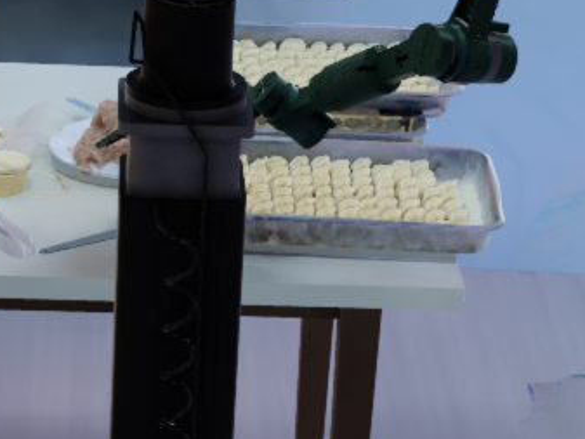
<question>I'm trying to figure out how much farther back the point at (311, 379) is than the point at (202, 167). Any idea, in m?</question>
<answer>1.24 m</answer>
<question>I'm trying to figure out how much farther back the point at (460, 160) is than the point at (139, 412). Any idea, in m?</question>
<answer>0.68 m</answer>
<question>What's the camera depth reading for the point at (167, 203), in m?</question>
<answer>2.98 m</answer>
